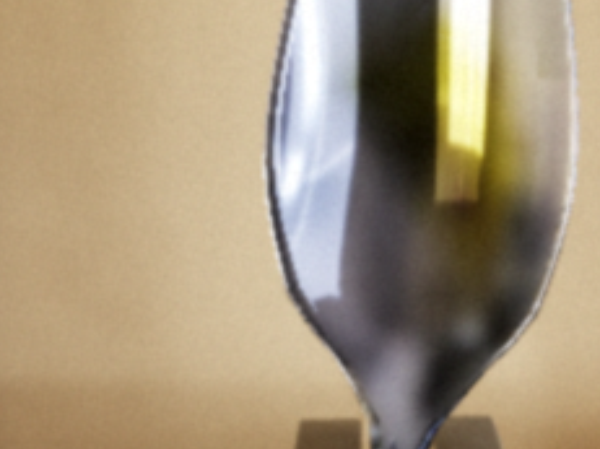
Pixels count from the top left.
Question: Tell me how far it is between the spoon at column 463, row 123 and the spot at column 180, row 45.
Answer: 37.2 centimeters

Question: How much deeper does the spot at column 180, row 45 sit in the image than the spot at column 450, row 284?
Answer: 36.2 centimeters

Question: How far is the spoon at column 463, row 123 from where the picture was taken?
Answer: 13.9 centimeters

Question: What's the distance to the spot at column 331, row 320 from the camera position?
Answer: 14.1 centimeters

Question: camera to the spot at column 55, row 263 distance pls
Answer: 51.6 centimeters

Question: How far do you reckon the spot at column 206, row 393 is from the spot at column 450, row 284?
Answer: 38.5 centimeters

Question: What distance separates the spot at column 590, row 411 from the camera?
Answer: 51.0 centimeters

